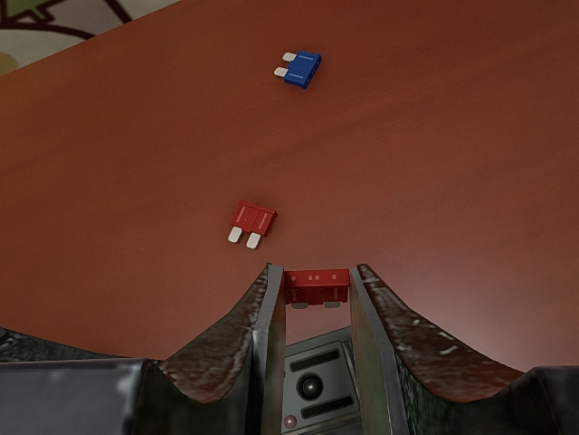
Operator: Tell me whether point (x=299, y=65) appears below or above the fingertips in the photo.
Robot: Above.
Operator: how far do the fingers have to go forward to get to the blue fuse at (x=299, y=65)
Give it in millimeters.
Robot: 151
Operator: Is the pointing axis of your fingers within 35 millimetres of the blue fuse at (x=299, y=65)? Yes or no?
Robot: No.
